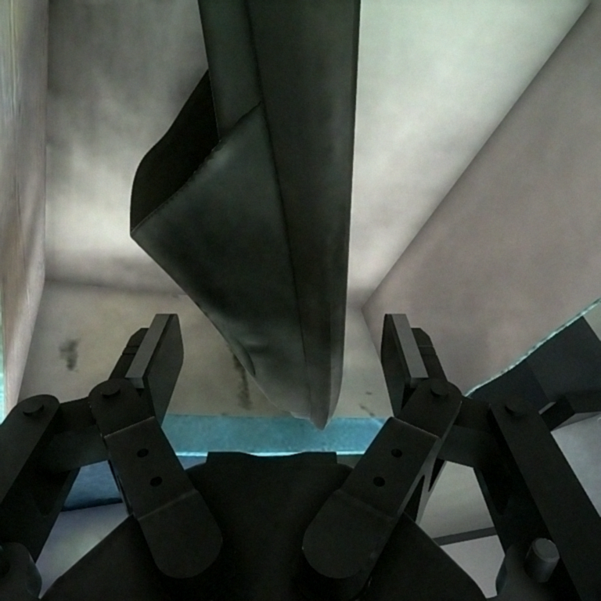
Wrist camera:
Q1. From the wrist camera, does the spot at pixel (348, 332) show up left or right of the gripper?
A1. right

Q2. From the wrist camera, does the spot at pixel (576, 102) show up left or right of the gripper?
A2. right

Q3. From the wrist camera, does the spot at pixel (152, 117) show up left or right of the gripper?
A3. left

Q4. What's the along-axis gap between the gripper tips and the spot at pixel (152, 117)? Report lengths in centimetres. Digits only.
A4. 5.8

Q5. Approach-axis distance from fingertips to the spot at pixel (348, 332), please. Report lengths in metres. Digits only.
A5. 0.105

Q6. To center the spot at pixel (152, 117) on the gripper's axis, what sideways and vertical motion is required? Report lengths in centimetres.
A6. 5.3 to the left; 6.5 up

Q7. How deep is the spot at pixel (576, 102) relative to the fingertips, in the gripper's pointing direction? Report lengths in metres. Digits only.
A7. 0.060

